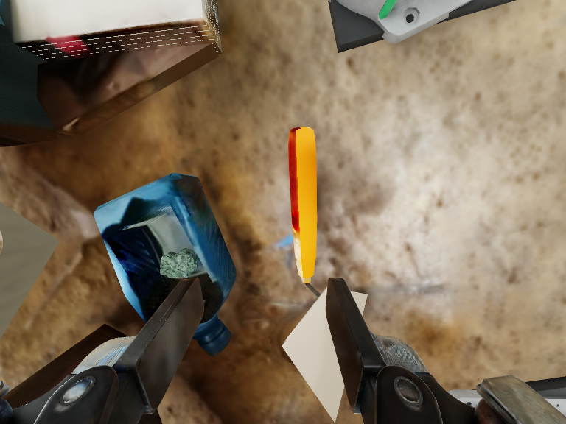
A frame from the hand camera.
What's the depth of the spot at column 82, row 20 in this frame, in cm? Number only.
17.2
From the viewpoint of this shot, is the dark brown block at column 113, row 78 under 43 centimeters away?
yes
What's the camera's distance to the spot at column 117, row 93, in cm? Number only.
20.1
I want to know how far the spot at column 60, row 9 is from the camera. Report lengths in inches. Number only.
6.8
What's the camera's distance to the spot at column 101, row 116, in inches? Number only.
8.5
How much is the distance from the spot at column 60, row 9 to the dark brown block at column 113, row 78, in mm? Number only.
59
